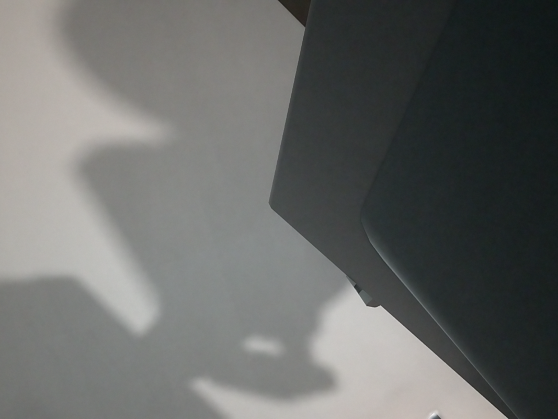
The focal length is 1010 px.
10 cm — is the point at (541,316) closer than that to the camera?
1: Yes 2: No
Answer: 2
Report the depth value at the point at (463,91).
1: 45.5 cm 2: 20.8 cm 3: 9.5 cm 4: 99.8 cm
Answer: 2
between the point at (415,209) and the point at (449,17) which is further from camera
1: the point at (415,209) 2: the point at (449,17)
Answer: 1
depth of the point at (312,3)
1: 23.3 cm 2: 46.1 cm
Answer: 1
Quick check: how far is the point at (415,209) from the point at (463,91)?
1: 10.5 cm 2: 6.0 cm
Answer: 2
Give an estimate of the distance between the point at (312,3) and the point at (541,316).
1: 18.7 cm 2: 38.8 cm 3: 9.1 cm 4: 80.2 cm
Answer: 3
